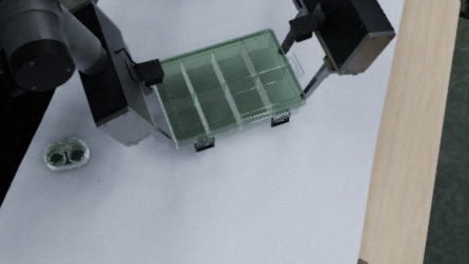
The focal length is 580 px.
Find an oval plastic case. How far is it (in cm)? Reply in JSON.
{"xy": [79, 151], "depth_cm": 82.4}
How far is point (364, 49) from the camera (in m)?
0.706
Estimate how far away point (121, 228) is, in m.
0.801
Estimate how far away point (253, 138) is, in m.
0.868
